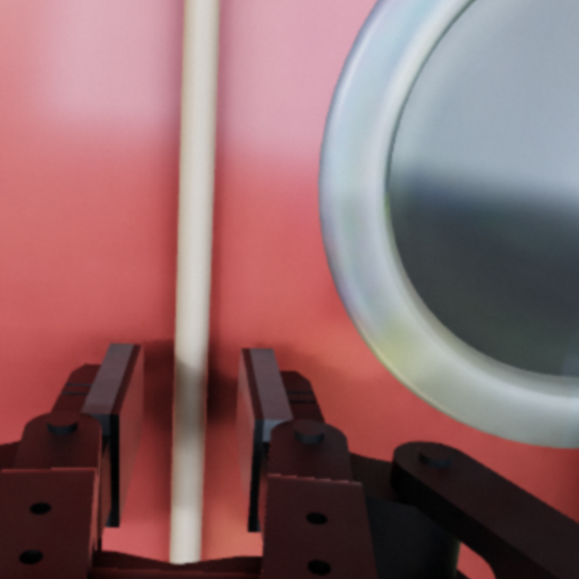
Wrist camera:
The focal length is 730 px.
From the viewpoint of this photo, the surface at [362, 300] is 16 centimeters away.
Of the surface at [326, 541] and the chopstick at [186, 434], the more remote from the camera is the chopstick at [186, 434].
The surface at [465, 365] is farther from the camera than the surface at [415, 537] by 6 centimeters.
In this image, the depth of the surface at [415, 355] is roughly 17 centimeters.
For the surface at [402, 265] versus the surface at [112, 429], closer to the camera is the surface at [112, 429].
